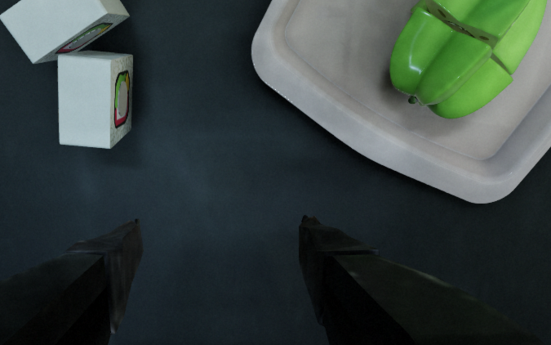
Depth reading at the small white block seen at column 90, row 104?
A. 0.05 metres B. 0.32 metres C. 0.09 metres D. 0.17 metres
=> D. 0.17 metres
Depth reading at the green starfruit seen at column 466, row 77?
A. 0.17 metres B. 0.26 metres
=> A. 0.17 metres
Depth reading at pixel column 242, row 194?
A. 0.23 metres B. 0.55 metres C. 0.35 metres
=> A. 0.23 metres
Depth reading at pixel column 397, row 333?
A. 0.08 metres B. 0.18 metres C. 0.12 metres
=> A. 0.08 metres
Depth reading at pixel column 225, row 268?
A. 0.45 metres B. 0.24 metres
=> B. 0.24 metres
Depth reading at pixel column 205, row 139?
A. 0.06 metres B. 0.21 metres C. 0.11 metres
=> B. 0.21 metres
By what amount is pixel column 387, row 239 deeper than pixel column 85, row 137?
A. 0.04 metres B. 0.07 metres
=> B. 0.07 metres
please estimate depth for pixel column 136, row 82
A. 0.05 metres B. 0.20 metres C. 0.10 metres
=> B. 0.20 metres
